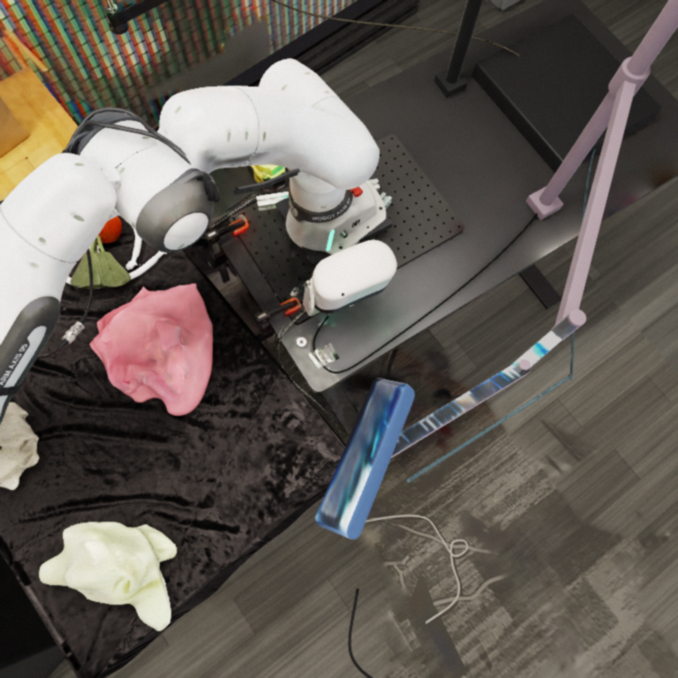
Of the pink cloth at (x=142, y=365) and the pale green cloth at (x=98, y=567), the one with the larger depth is the pink cloth.
From the pink cloth at (x=142, y=365) to the spot at pixel (x=453, y=128) it is 93.4 centimeters.
The spot at pixel (x=481, y=392) lies at roughly 76.2 centimeters from the camera.
Comparing the spot at pixel (x=290, y=505) and the spot at pixel (x=499, y=422), the more distant object is the spot at pixel (x=290, y=505).
The depth of the spot at pixel (x=453, y=128) is 146.7 centimeters.
The estimated depth of the spot at pixel (x=44, y=364) from the camera is 117.7 centimeters.
